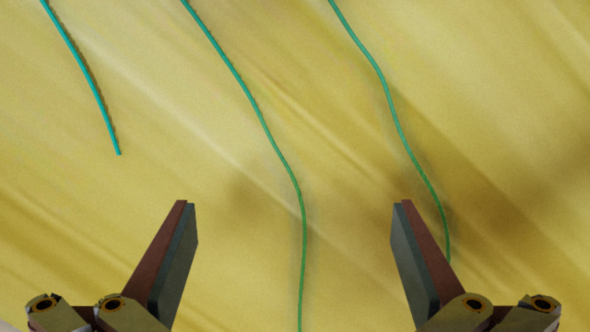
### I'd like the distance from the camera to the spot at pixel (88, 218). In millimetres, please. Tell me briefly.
It's 294 millimeters away.

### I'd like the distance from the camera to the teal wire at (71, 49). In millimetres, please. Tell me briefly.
It's 250 millimeters away.

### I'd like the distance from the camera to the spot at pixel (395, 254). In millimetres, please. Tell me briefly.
It's 195 millimeters away.

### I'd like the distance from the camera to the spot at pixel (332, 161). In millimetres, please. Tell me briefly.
It's 278 millimeters away.

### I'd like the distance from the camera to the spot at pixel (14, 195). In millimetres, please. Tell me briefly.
It's 289 millimeters away.

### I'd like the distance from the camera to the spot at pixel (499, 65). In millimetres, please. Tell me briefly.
It's 256 millimeters away.

